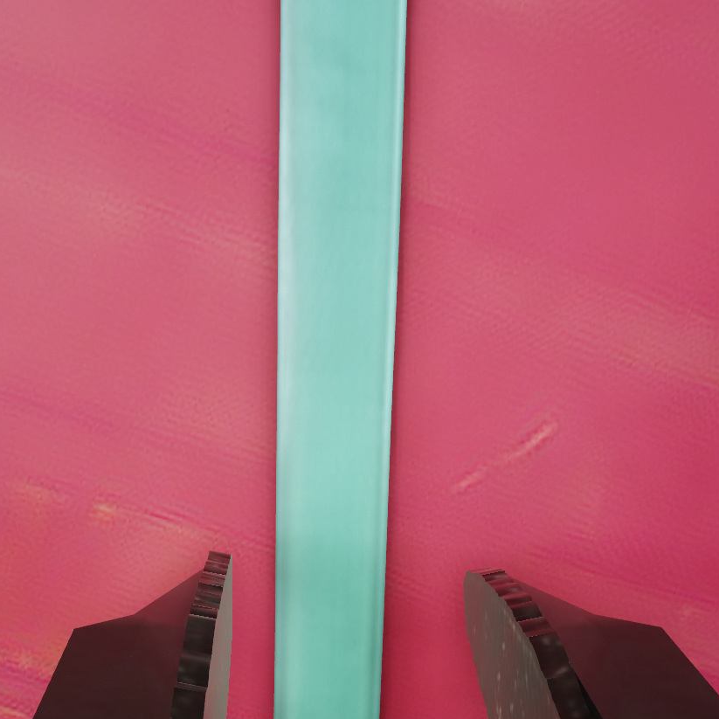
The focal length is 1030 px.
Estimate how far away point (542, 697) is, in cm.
9.3
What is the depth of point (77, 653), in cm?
9.4
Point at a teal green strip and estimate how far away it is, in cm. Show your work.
Position in the image: (330, 338)
Opposite edges: (277, 446), (389, 447)
Span in the image = √((389 - 277)² + (447 - 446)²) = 112 px
True span ≈ 1.6 cm
Depth = focal length × true span / span in the image = 1030 × 1.6 / 112 = 14.7 cm
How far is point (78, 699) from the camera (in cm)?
8.5
